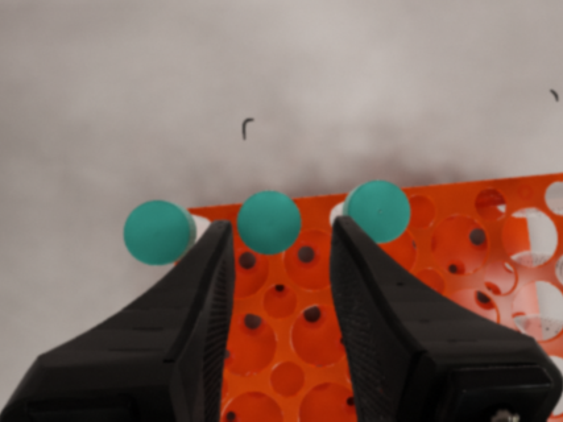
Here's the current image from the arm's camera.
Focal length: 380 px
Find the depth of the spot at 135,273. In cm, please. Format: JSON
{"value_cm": 24.0}
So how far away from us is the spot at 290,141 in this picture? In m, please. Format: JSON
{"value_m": 0.246}
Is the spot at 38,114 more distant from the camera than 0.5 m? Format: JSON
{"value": false}
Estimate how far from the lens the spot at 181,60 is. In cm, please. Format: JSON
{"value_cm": 24.9}
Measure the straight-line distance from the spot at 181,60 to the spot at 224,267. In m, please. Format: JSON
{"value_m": 0.191}
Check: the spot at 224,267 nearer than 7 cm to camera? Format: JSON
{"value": false}
